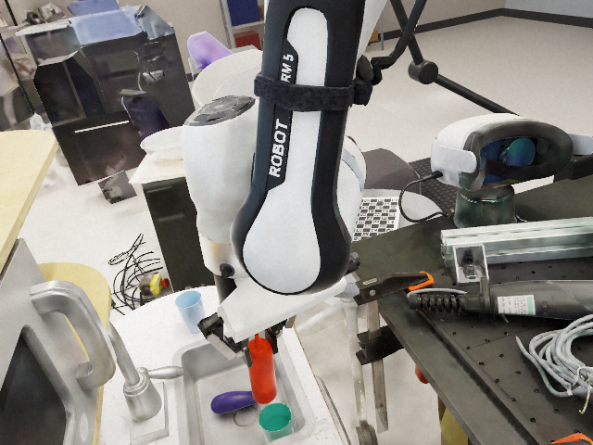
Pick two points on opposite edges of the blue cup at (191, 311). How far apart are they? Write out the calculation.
Real size: about 4.1 cm
Edges: (181, 317), (203, 306)
Apparent size = sqrt((203 - 181)^2 + (317 - 306)^2) = 25 px
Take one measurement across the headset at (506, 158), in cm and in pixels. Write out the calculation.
Real size: about 10.8 cm
Edges: (499, 113), (511, 184)
Apparent size = sqrt((511 - 499)^2 + (184 - 113)^2) = 72 px
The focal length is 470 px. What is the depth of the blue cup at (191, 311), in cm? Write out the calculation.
Distance = focal length * real size / apparent size = 470 * 4.1 / 25 = 77.1 cm
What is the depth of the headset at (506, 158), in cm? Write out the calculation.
Distance = focal length * real size / apparent size = 470 * 10.8 / 72 = 70.5 cm
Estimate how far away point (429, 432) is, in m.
1.215
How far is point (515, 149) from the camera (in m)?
0.691
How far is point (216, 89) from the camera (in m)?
1.064
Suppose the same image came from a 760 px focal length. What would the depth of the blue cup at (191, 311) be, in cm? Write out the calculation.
Distance = focal length * real size / apparent size = 760 * 4.1 / 25 = 124.6 cm
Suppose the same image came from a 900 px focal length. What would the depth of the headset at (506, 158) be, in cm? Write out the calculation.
Distance = focal length * real size / apparent size = 900 * 10.8 / 72 = 135.0 cm
